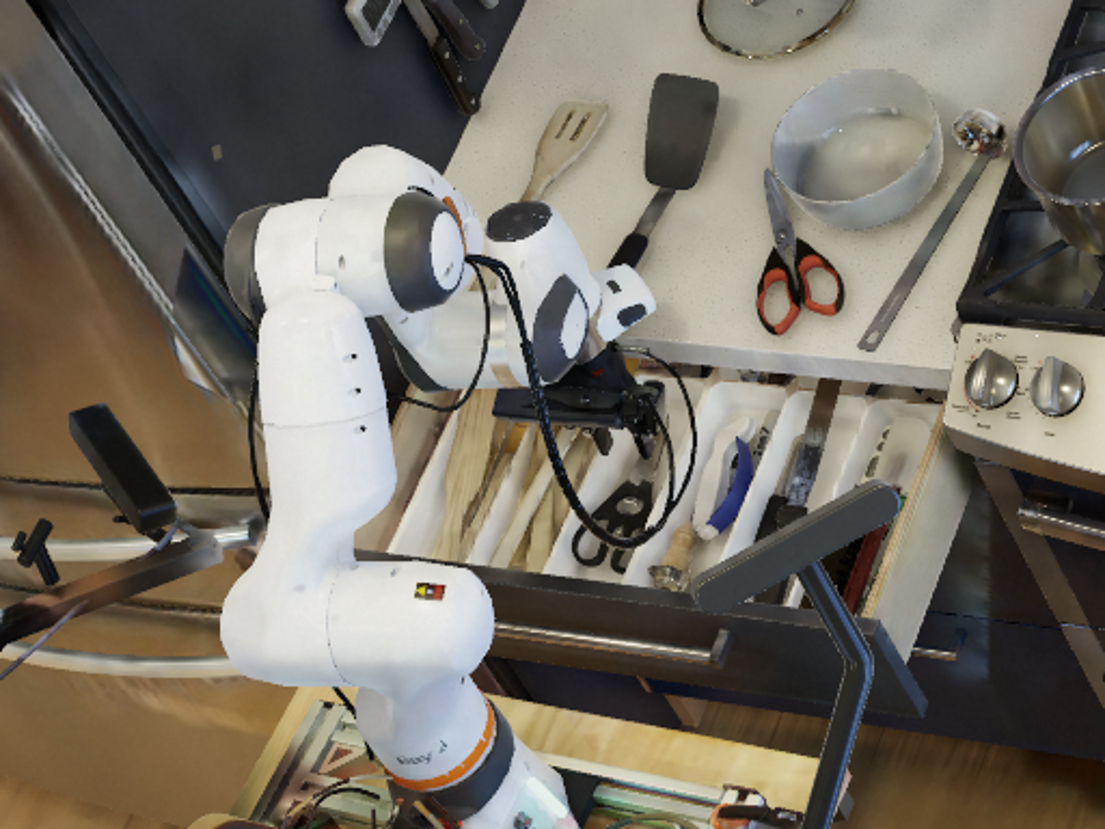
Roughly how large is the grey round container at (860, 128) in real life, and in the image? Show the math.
True size ≈ 17.7 cm
Opposite edges: (790, 196), (932, 101)
Size in the image = √((932 − 790)² + (196 − 101)²) = 171 px
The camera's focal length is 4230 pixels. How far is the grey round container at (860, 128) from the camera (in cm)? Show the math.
Distance = focal length × true size ÷ size in the image = 4230 × 17.7 ÷ 171 = 437.8 cm
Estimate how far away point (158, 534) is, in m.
4.080
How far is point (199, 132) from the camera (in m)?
4.162
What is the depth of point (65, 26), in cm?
400.5
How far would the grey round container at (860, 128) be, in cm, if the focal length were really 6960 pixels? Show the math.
Distance = focal length × true size ÷ size in the image = 6960 × 17.7 ÷ 171 = 720.4 cm
